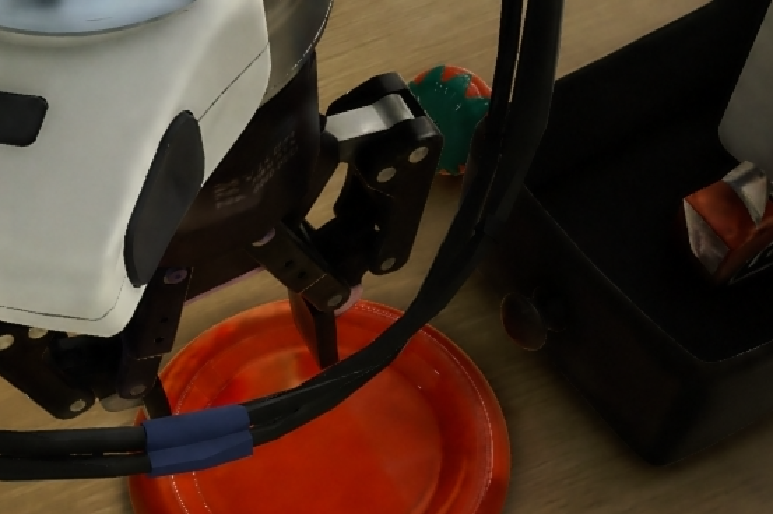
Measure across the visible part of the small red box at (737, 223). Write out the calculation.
Physical span ~ 3.9 cm
Edge pixels: (712, 183), (764, 268)
Apparent span = sqrt((764 - 712)**2 + (268 - 183)**2) = 100 px
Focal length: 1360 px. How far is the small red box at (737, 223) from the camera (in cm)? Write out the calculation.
Distance = focal length * physical span / apparent span = 1360 * 3.9 / 100 = 53.0 cm
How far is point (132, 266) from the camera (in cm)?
24.9
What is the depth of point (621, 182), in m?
0.577
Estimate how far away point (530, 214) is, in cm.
50.0
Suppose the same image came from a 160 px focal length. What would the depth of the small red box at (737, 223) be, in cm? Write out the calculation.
Distance = focal length * physical span / apparent span = 160 * 3.9 / 100 = 6.2 cm
